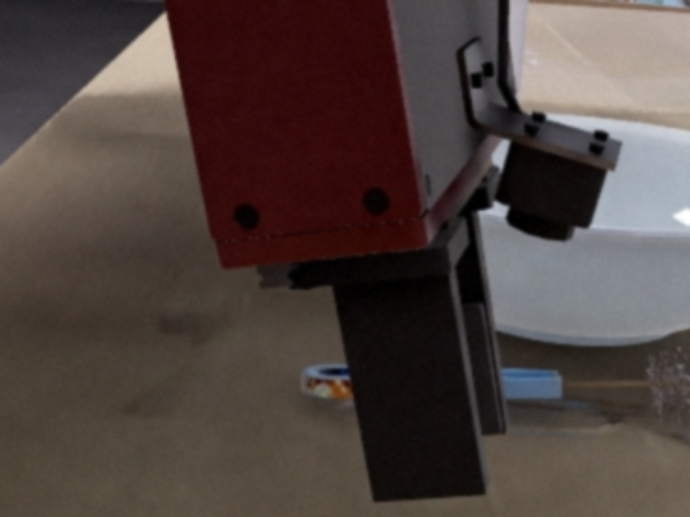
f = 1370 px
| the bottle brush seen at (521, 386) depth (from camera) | 44.5cm. |
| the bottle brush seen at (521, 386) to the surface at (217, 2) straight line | 22.0cm. |
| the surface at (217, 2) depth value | 26.2cm. |
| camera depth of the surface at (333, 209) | 26.8cm. |
